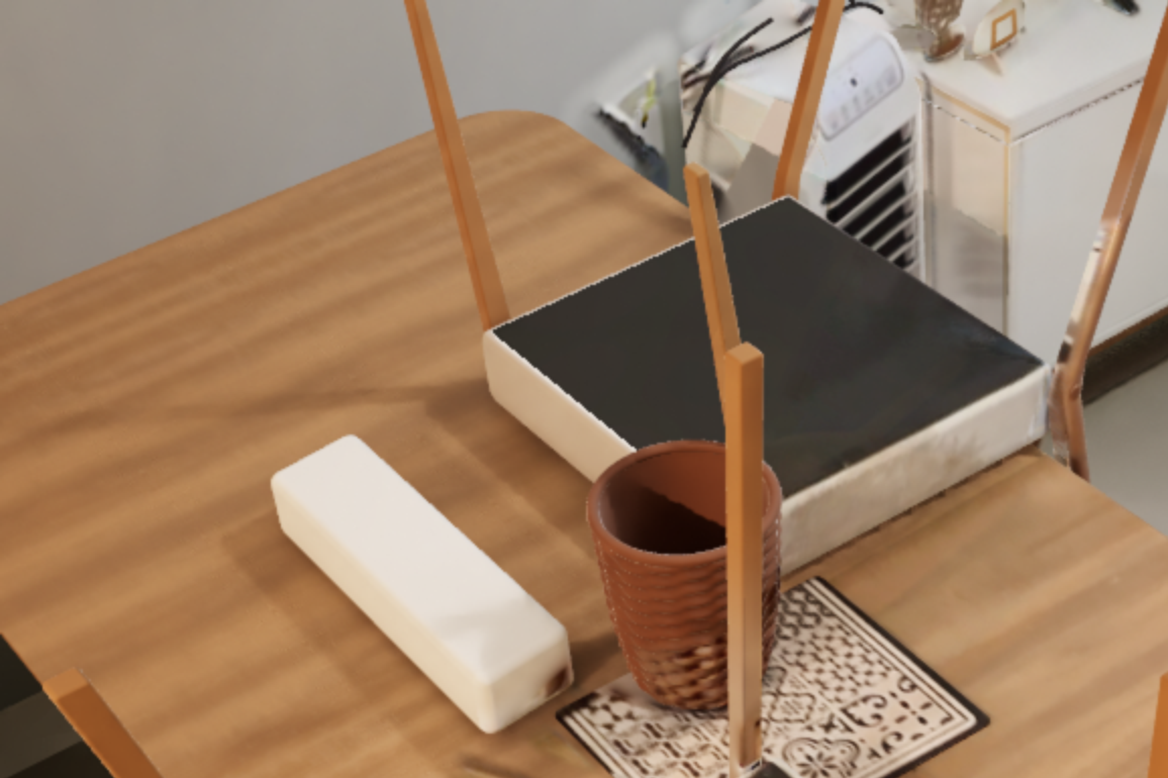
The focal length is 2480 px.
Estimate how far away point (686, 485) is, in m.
2.154
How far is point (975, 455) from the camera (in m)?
2.358
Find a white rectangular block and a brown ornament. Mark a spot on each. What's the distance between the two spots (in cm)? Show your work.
White rectangular block: pixel (479, 663), depth ≈ 211.5 cm
Brown ornament: pixel (932, 17), depth ≈ 328.3 cm
Gap across the image ≈ 93.6 cm
Depth gap = 328.3 - 211.5 = 116.8 cm
Total distance = sqrt(gap across the image^2 + depth gap^2) = sqrt(93.6^2 + 116.8^2) = 149.7 cm
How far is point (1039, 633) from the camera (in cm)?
220.9
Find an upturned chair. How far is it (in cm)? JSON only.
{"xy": [863, 364], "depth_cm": 238.1}
